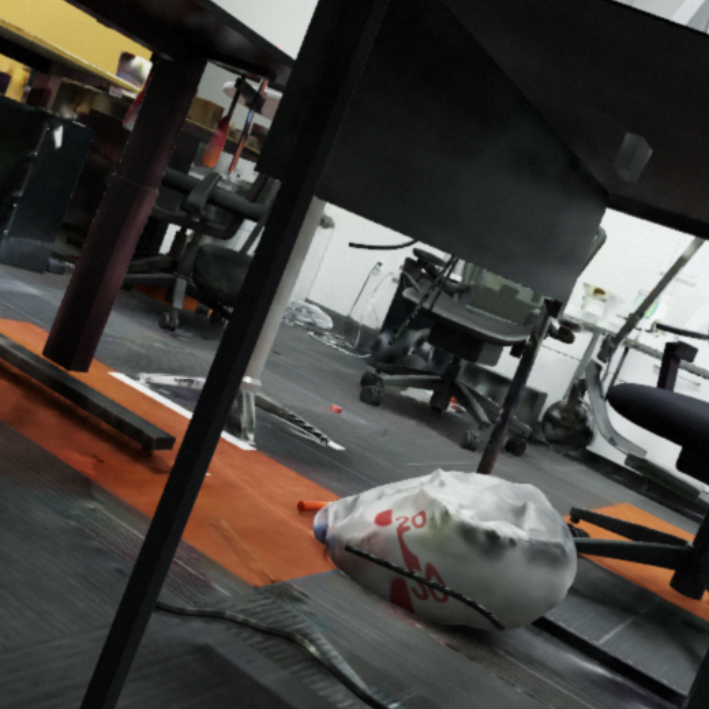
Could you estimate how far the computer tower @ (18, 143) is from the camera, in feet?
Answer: About 10.2 feet
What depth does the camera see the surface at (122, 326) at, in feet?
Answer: About 9.5 feet
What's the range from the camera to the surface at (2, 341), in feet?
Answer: About 6.1 feet
